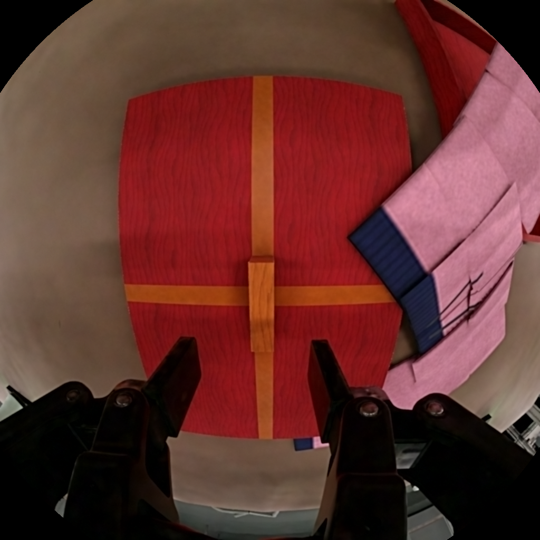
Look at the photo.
Any idea how far point (186, 501) is from point (237, 155), in centimetres?

66.1

Can you tell how far point (427, 203) is from the camera, in centimetres?

12.5

how far between point (95, 318) and point (46, 200)
(Unit: centimetres)

14.9

How far off is point (237, 155) from whoever took this picture, in centimetres?

13.1

How far off is point (46, 200) from whoever took this picture, in centimetres?

15.1

Given 10 cm, is point (95, 318) nearer the camera than that? Answer yes or no.

No.

